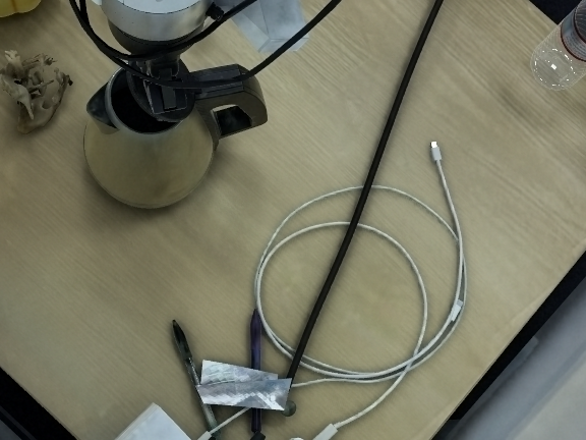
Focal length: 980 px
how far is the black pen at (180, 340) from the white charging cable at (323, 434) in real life 7.1 inches
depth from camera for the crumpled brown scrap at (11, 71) 41.1 inches
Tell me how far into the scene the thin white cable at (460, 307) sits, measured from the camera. 43.3 inches
